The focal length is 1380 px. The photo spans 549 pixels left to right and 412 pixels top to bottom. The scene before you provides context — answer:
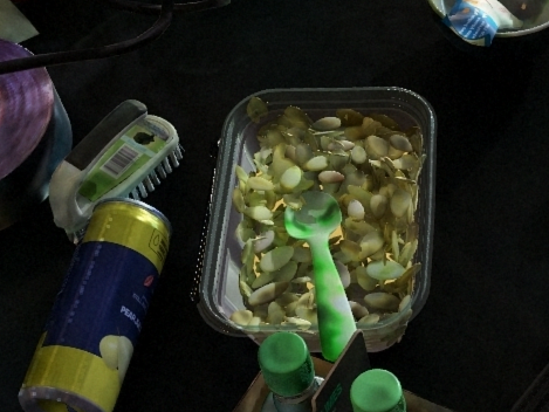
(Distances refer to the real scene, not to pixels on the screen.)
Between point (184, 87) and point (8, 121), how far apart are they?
133 mm

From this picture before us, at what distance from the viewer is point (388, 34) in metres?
1.027

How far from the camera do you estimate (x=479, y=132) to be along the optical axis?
0.958m

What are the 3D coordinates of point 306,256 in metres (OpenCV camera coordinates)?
(0.020, 0.033, 0.885)

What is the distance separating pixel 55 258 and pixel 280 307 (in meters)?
0.180

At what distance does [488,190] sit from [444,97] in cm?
8.9

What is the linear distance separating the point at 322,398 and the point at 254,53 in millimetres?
420

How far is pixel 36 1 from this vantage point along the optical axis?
1.111 metres

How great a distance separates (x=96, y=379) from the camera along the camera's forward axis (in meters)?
0.841

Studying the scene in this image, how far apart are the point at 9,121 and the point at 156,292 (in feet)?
0.538

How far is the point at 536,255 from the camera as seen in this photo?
2.921 feet

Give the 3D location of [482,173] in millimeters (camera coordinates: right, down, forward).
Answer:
(143, -22, 936)

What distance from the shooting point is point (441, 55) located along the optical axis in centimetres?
100.5

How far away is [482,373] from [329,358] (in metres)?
0.117

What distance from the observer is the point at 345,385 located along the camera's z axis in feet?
2.288

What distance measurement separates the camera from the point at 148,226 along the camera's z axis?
90.0 centimetres

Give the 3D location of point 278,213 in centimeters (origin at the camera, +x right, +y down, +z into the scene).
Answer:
(0.2, 0.5, 89.9)

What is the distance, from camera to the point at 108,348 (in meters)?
0.853
